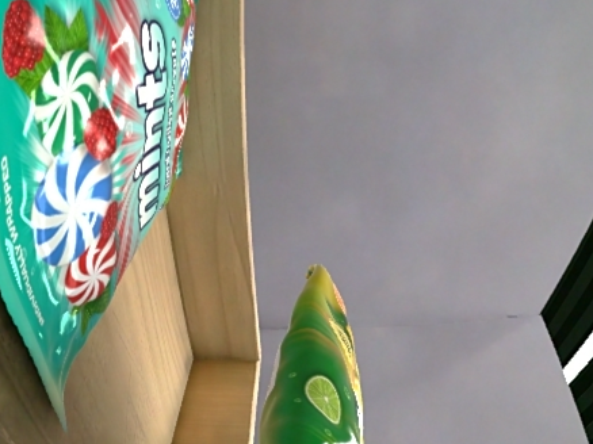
Operator: camera-to-pixel (165, 421) minus camera-to-yellow green candy bag near (318, 353) (cm)? Round it.
Robot: ~13 cm
Operator: For pixel (77, 138) and pixel (194, 326), whose distance to the camera is larger?
Robot: Pixel (194, 326)
Operator: From the yellow green candy bag near (318, 353), how far is pixel (77, 138) (cm)? Round it.
Robot: ~9 cm
Operator: When you look at this photo, can you tell me which of the two, pixel (199, 370) or the teal candy bag near (117, 72), is positioned farther away from the camera that took it?
Robot: Pixel (199, 370)
Operator: Along the viewing direction, how far away is pixel (20, 175) (cm)? Round it.
Robot: ~9 cm
Operator: What depth does the camera see pixel (95, 113) at (cm)? Round it.
Robot: ~11 cm
Operator: Depth estimate for pixel (276, 391), please. Report lengths in cm. Round it.
Robot: ~10 cm
